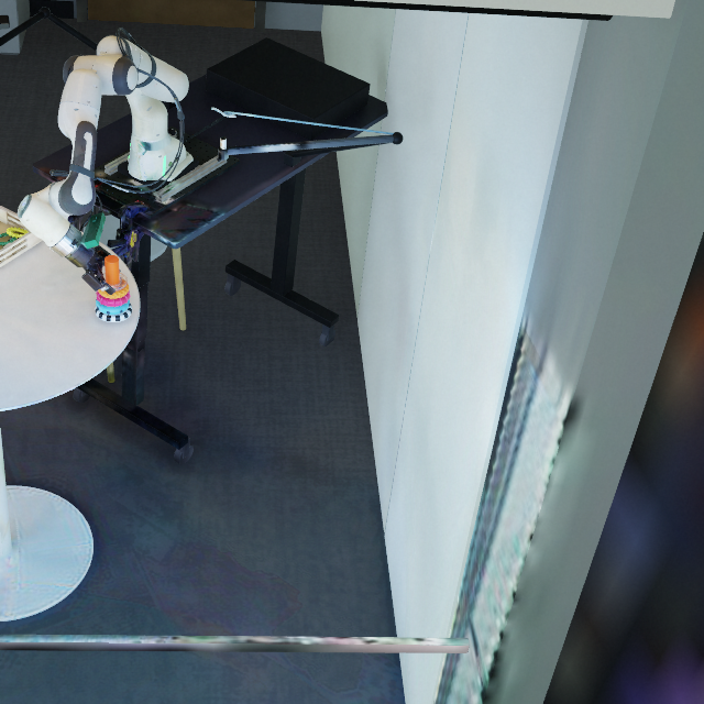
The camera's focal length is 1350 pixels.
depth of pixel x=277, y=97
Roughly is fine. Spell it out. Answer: four hundred seventy-seven centimetres
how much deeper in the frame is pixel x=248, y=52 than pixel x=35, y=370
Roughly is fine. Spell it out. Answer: one hundred twenty-eight centimetres
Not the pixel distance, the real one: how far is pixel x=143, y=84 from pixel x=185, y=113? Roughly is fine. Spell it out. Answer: seventy-three centimetres
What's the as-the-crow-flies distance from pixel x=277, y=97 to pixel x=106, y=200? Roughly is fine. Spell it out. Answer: eighty centimetres
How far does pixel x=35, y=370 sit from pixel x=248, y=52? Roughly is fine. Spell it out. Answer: one hundred seventy-nine centimetres
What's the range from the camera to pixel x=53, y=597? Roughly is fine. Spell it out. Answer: four hundred forty-three centimetres
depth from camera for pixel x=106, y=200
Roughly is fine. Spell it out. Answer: four hundred thirty-two centimetres
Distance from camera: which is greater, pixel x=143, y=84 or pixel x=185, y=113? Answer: pixel x=185, y=113
